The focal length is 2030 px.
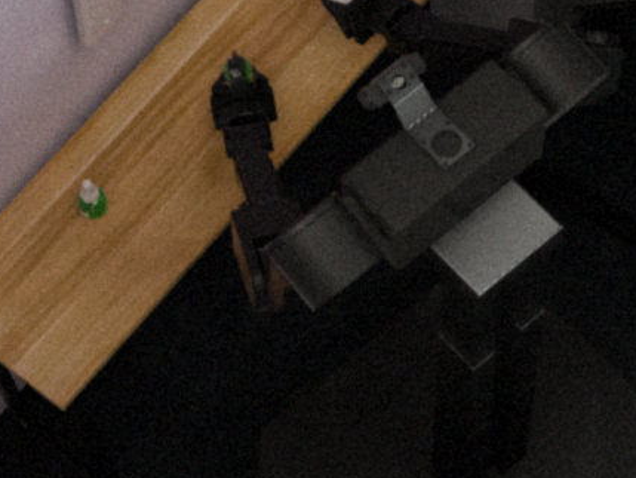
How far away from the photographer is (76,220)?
3.27 meters

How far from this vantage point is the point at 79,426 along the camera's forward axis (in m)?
3.38

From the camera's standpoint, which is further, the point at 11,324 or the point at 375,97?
the point at 11,324

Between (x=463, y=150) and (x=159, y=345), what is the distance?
4.653ft

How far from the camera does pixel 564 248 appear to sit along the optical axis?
3942 millimetres

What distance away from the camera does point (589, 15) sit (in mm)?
4161

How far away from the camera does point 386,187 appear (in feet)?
8.49

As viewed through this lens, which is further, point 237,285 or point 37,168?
point 237,285

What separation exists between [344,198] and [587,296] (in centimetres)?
139.6

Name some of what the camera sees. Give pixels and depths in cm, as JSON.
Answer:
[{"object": "white power strip", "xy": [88, 5], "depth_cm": 306.4}]

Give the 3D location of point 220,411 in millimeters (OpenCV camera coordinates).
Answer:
(-185, 326, 3831)

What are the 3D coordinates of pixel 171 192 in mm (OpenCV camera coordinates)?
(-237, -75, 3281)

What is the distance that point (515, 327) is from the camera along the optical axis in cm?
294.3

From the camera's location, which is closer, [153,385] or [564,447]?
[564,447]

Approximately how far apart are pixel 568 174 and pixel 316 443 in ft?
2.75

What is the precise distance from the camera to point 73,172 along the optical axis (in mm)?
3304

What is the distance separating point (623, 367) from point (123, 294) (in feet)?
3.59

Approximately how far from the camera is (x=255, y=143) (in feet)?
10.30
